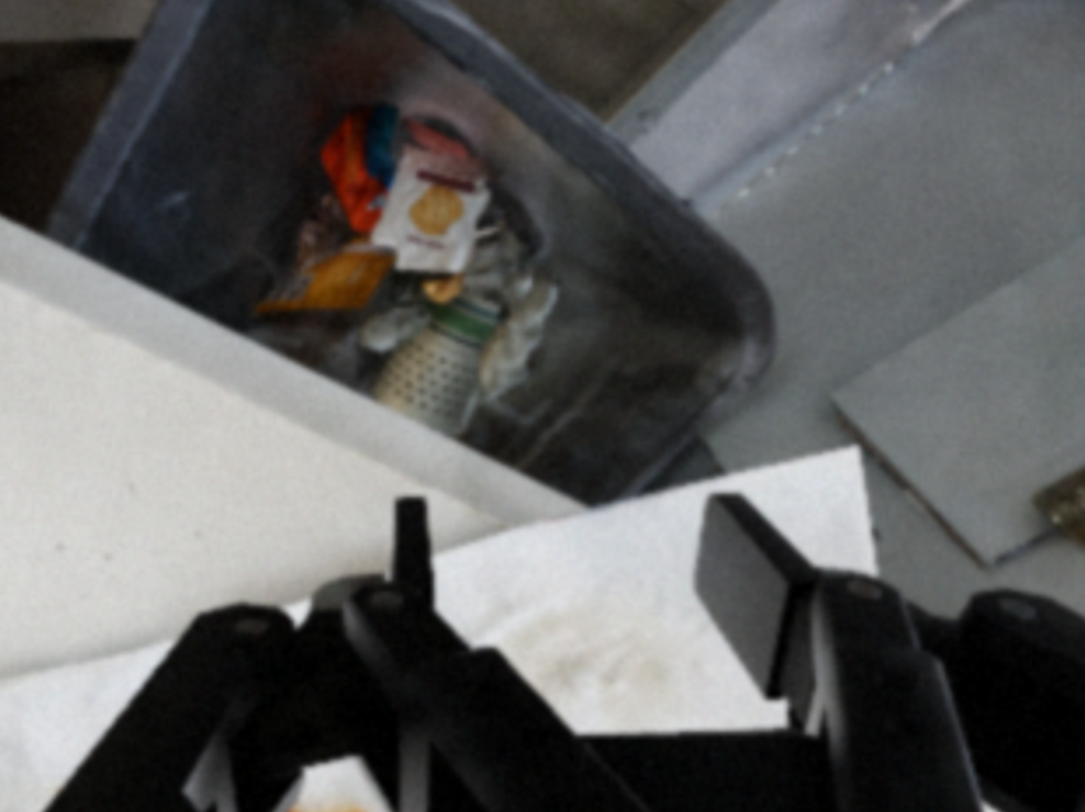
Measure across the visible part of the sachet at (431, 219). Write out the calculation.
Real size: about 7.2 cm
Edge pixels: (387, 203), (479, 237)
Size in pixels = sqrt((479 - 387)^2 + (237 - 203)^2) = 98 px
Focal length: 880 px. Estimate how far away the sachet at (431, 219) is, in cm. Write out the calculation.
Distance from the camera = focal length * real size / size in pixels = 880 * 7.2 / 98 = 64.7 cm
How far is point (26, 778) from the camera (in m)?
0.28
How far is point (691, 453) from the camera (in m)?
0.56
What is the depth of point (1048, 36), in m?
0.66
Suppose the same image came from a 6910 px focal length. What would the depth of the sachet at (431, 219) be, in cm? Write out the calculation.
Distance from the camera = focal length * real size / size in pixels = 6910 * 7.2 / 98 = 507.7 cm
